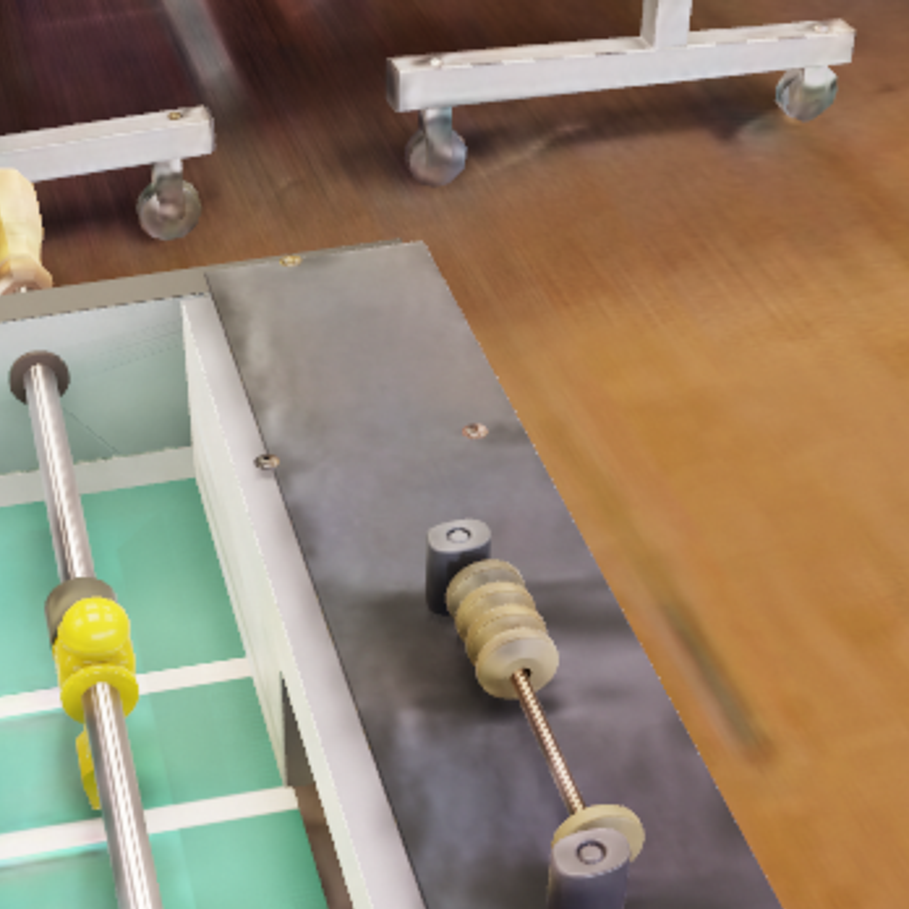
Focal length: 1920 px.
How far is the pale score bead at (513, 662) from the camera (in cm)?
68.6
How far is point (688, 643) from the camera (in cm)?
199.5
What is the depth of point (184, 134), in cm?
258.7
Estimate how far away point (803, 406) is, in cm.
230.5
